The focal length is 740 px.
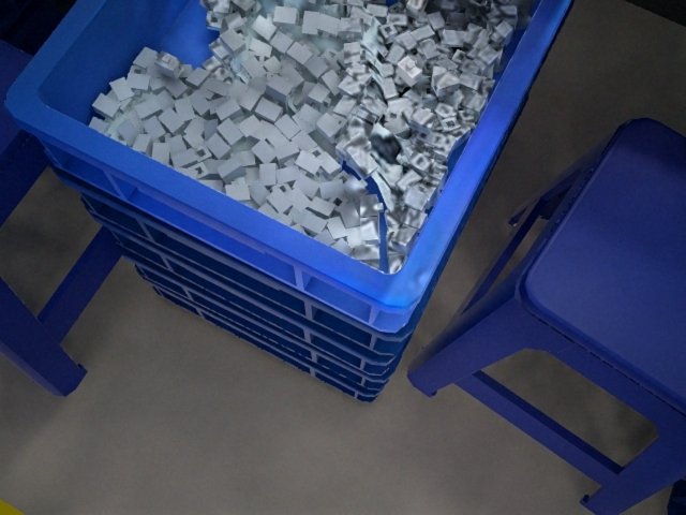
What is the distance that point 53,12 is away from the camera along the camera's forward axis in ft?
4.509

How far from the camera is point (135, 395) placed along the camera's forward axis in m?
1.210

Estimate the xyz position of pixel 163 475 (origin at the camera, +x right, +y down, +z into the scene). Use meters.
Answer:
(-0.285, 0.346, 1.170)

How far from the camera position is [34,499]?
115.6 cm

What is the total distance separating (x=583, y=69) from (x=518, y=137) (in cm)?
20.3

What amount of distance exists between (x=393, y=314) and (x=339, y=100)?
243mm

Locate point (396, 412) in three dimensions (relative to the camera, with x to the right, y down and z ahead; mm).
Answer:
(87, 253, 1207)

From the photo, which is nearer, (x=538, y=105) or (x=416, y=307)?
(x=416, y=307)

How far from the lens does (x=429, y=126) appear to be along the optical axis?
75.2 cm

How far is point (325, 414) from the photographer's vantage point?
1.205 m

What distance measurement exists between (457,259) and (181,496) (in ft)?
1.976

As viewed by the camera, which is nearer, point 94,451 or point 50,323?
point 50,323

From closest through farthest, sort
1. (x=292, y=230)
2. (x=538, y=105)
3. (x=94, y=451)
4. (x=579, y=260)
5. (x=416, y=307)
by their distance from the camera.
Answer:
(x=292, y=230) → (x=416, y=307) → (x=579, y=260) → (x=94, y=451) → (x=538, y=105)

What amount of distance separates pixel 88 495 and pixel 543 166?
3.148 feet

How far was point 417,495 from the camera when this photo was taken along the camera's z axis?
1.166 meters

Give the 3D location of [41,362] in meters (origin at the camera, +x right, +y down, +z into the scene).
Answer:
(-0.447, 0.155, 1.093)

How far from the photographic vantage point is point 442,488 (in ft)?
3.837

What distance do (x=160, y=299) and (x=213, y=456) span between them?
0.919 feet

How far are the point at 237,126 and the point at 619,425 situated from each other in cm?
82.1

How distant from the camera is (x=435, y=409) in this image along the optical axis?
121.0 centimetres

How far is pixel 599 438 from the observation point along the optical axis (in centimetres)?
119.8

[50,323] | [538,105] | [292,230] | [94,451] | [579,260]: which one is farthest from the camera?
[538,105]

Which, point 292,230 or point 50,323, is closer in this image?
point 292,230
